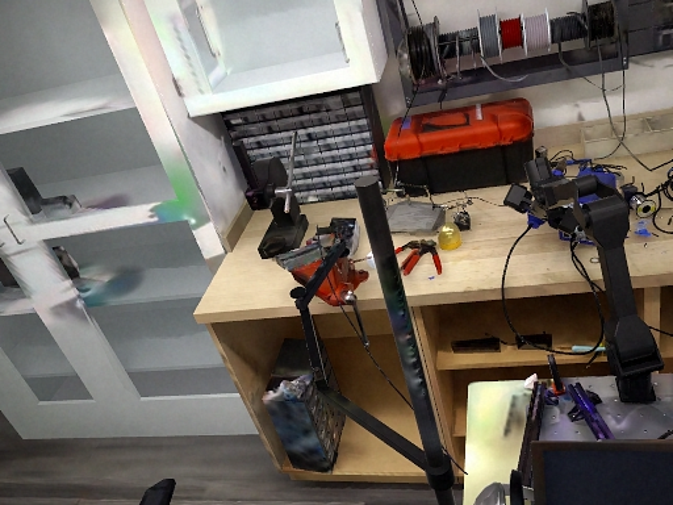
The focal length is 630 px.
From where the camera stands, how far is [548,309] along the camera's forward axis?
1952 mm

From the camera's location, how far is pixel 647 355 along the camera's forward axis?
1.199 metres

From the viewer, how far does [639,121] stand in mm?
2026

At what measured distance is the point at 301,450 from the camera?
221.8cm

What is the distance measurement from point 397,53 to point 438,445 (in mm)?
1345

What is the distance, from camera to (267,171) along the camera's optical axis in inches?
74.29

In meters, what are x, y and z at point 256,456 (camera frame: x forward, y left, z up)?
(2.584, 0.328, -0.844)

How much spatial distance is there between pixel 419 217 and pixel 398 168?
226 millimetres

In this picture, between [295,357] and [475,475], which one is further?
[295,357]

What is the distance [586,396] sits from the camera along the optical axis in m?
1.250

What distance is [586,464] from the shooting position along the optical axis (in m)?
0.802

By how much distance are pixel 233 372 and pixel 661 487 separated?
57.92 inches

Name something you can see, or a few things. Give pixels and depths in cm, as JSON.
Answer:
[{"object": "red handled pliers", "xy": [423, 243], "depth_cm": 184.8}, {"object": "soldering tip cleaner", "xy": [451, 232], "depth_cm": 178.3}, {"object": "grey board", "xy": [416, 221], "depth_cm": 191.6}]

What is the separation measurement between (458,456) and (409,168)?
0.995 metres

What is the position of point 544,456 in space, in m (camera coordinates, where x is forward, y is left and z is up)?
(0.818, -0.272, -0.267)

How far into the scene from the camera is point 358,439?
92.25 inches

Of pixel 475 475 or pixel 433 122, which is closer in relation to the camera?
pixel 475 475

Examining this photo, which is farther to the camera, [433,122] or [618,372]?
[433,122]
